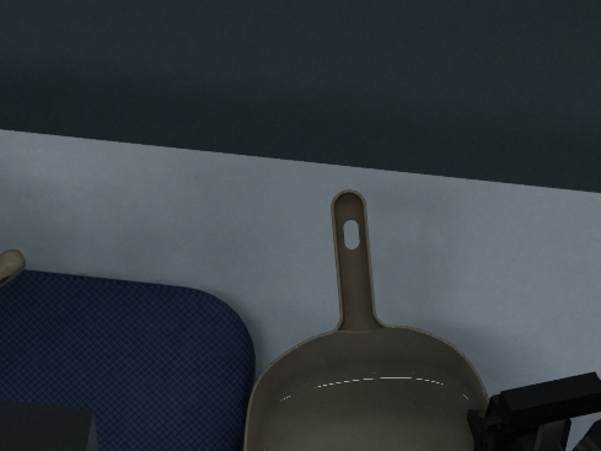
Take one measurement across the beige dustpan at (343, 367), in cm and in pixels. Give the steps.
Real size ≈ 18.8 cm
Endpoints: (264, 369), (474, 366)
Size in the image = √((474 − 264)² + (369 − 366)²) = 210 px
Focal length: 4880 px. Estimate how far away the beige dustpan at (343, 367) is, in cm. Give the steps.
Depth = focal length × real size ÷ size in the image = 4880 × 18.8 ÷ 210 = 436.9 cm
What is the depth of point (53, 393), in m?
4.473
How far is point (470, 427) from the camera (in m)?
4.389
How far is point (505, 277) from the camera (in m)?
4.530
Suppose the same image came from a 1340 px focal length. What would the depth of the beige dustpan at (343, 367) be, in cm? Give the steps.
Depth = focal length × real size ÷ size in the image = 1340 × 18.8 ÷ 210 = 120.0 cm
